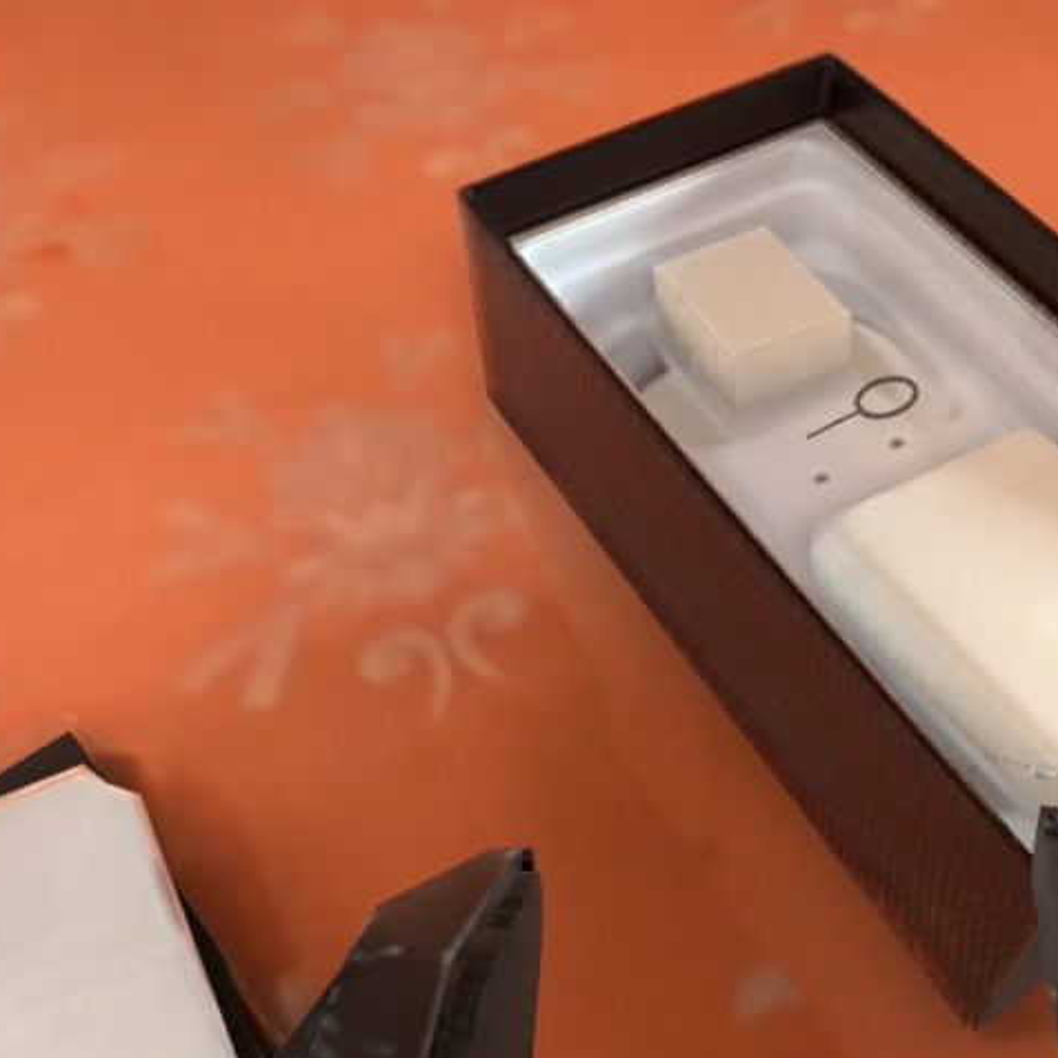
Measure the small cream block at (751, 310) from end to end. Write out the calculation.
Actual size ≈ 3.6 cm
Opposite edges: (725, 240), (784, 395)
Size in the image = sqrt((784 - 725)^2 + (395 - 240)^2) = 166 px
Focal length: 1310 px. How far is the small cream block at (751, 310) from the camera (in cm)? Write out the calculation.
Depth = focal length * actual size / size in the image = 1310 * 3.6 / 166 = 28.4 cm
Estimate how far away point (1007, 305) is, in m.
0.274
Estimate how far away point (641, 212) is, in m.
0.292
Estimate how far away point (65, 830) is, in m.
0.230
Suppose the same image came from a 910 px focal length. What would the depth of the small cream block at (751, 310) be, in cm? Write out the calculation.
Depth = focal length * actual size / size in the image = 910 * 3.6 / 166 = 19.7 cm
